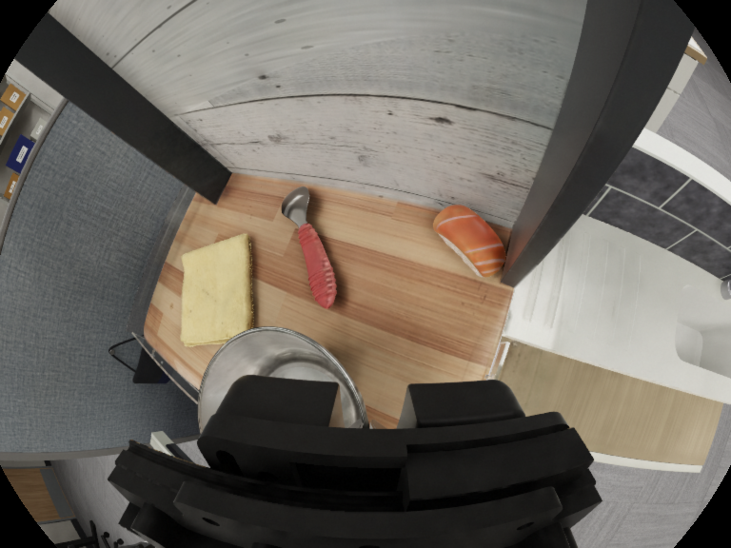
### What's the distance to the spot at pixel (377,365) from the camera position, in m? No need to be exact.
Approx. 0.21 m

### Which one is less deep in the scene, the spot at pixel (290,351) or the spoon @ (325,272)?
The spot at pixel (290,351)

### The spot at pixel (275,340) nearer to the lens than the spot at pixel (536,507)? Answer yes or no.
No

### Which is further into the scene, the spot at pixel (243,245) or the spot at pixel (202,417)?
The spot at pixel (243,245)

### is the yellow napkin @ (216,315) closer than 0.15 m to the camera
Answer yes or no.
No

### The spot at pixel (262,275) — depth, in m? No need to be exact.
Approx. 0.27 m

